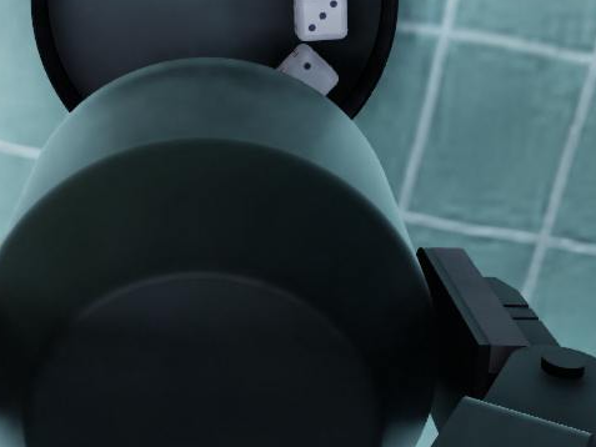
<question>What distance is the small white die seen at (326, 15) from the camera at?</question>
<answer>20.1 cm</answer>
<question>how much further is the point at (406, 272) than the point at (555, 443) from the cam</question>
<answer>3.9 cm</answer>
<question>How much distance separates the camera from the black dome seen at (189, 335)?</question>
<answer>11.1 cm</answer>
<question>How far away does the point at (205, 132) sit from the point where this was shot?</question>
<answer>12.3 cm</answer>
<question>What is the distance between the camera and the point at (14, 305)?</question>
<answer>11.7 cm</answer>
